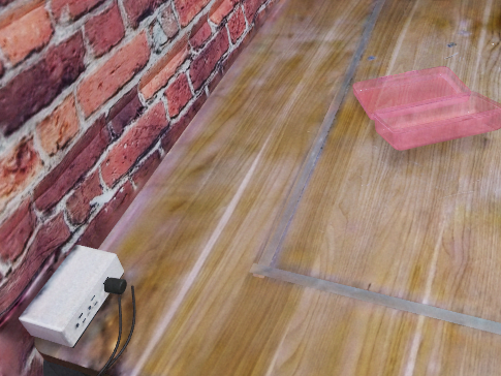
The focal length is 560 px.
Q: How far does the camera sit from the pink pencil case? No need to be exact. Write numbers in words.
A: forty-four inches
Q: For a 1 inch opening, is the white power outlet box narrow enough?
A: no
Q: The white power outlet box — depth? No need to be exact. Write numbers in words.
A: thirty-one inches
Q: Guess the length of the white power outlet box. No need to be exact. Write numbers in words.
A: six inches
